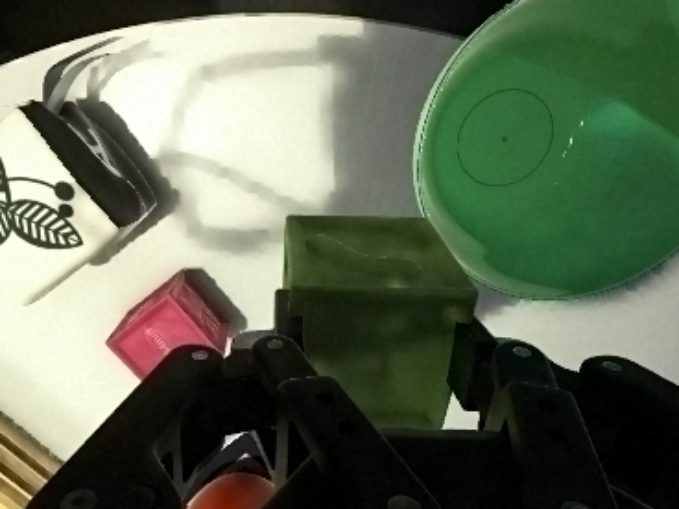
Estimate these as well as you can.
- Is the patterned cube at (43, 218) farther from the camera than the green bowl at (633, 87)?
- no
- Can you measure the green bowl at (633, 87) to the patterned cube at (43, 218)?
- 32.4 cm
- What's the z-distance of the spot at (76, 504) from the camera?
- 6.5 cm
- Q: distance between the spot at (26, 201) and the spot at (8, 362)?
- 17.7 cm
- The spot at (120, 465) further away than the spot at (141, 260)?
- no
